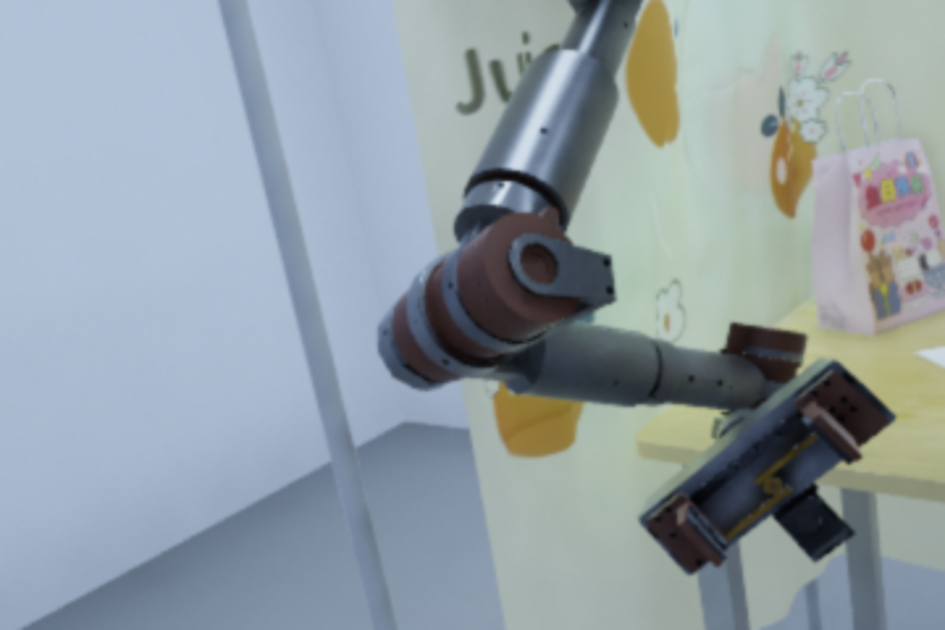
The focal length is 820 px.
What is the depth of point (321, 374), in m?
0.66
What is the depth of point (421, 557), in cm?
224.4
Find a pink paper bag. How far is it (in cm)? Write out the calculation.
Location: (904, 276)
Endpoints: (814, 222), (934, 191)
Apparent size = √((934 - 814)² + (222 - 191)²) = 124 px
Real size ≈ 15.0 cm
Depth = focal length · real size / apparent size = 820 · 15.0 / 124 = 99.2 cm
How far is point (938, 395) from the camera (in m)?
0.78
